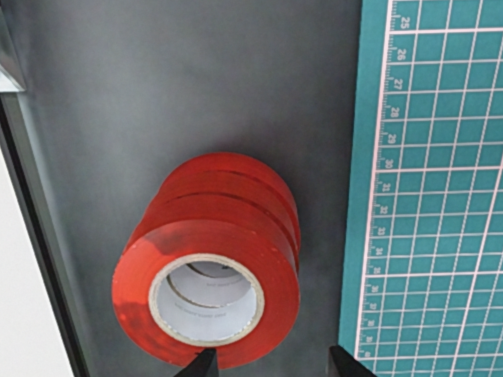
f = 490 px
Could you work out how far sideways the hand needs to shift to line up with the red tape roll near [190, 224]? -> 25mm to the left
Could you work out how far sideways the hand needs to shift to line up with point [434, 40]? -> 54mm to the right
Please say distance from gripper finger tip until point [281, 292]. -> approx. 25mm
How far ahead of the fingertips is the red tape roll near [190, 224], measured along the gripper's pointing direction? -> approx. 25mm
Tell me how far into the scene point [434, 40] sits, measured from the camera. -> approx. 166mm
